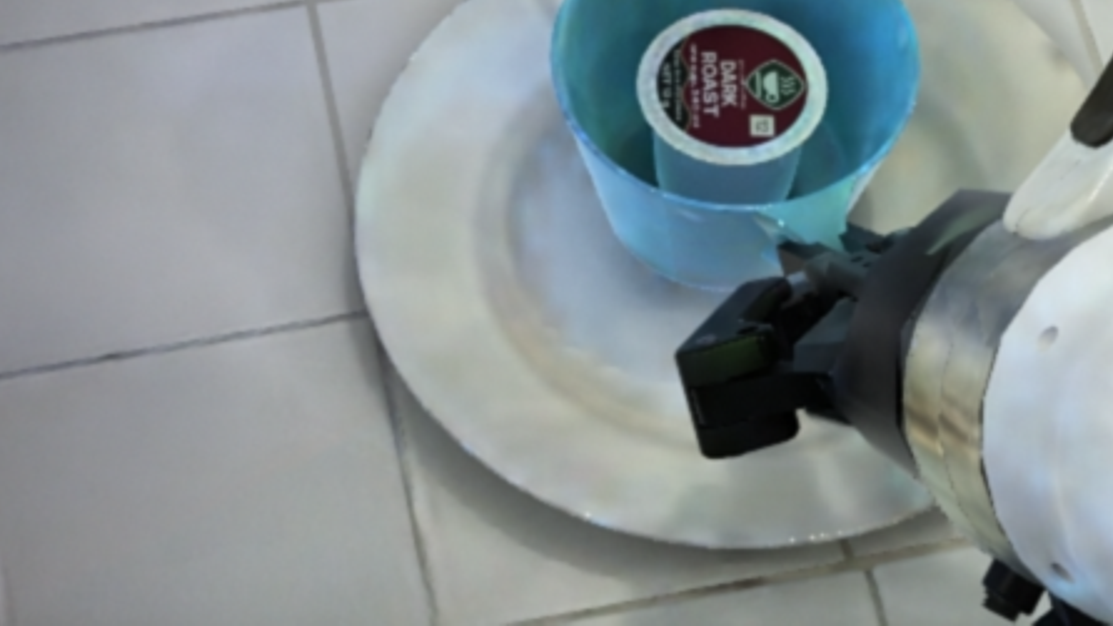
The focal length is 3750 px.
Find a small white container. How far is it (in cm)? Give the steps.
Pixel: (707, 115)
Edge pixels: (641, 107), (822, 107)
Size in the image = 822 - 641 = 181 px
True size: about 4.8 cm
Depth = focal length * true size / size in the image = 3750 * 4.8 / 181 = 99.4 cm
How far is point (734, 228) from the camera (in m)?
0.977
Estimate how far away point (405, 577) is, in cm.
99.5
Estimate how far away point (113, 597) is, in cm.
98.5
